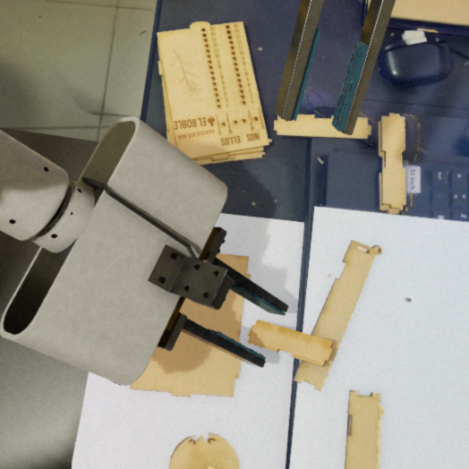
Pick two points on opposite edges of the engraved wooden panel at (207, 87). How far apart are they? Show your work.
Actual span ≈ 8.3 cm
Edges: (167, 95), (255, 79)
Apparent span = √((255 - 167)² + (95 - 79)²) = 89 px
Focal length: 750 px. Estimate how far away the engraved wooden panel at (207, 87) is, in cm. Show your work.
Depth = focal length × actual span / apparent span = 750 × 8.3 / 89 = 69.9 cm
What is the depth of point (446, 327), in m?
0.627
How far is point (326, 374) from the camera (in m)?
0.601
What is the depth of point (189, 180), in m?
0.525
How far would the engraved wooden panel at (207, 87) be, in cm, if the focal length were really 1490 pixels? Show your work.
Depth = focal length × actual span / apparent span = 1490 × 8.3 / 89 = 139.0 cm
